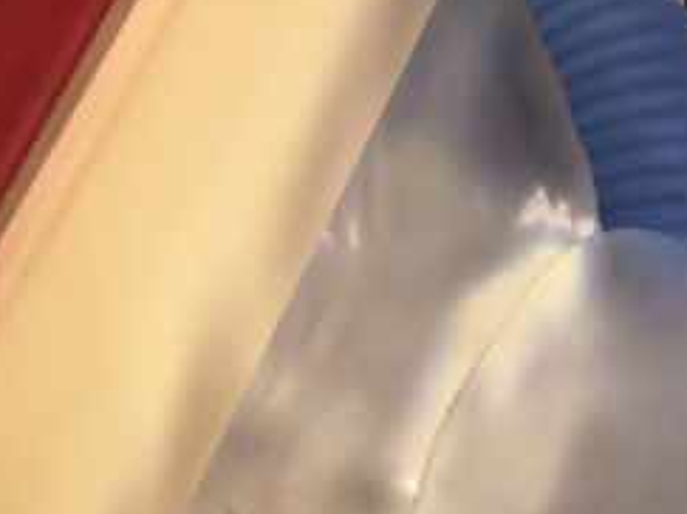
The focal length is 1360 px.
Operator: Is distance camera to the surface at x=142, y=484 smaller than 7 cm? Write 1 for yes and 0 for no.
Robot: 0
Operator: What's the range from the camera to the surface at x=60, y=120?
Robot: Roughly 10.2 cm.
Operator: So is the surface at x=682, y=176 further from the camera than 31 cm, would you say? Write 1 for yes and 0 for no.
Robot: 0
